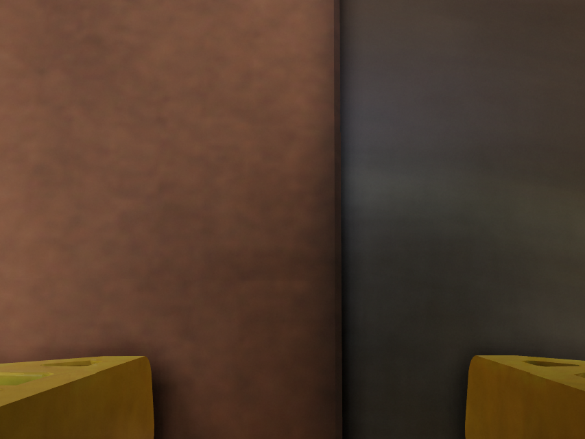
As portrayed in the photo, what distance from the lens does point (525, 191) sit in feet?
0.38

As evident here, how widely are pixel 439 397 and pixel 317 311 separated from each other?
24 mm

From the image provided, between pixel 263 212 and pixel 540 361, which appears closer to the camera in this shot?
pixel 540 361

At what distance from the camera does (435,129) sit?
118 millimetres

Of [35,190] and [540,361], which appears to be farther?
[35,190]

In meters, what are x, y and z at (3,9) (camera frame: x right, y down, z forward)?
(-0.051, -0.037, 0.118)

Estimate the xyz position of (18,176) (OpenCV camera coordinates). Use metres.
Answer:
(-0.045, -0.007, 0.110)

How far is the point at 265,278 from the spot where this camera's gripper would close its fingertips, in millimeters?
22

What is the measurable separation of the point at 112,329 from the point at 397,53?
0.07m

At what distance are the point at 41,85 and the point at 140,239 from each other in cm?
3.3

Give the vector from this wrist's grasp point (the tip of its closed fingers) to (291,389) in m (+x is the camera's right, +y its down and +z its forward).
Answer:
(-0.002, 0.002, 0.010)

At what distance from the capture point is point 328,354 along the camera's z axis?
103 millimetres

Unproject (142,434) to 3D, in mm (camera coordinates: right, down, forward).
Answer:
(-20, 29, 89)

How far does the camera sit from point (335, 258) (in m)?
0.11

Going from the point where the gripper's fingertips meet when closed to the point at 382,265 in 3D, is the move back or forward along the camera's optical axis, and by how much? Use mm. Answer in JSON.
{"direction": "forward", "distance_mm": 20}

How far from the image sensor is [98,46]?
116 millimetres

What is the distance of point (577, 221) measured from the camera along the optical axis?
0.11 metres

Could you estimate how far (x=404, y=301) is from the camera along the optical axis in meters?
0.11

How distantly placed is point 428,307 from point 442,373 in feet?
0.04

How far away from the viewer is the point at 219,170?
0.364ft

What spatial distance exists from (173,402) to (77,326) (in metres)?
0.02

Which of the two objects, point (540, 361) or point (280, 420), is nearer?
point (540, 361)

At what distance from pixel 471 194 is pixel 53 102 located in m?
0.07

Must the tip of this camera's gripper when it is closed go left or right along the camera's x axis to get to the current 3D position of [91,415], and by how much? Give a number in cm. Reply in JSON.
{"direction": "left", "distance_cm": 2.3}

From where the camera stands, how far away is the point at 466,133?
118 millimetres
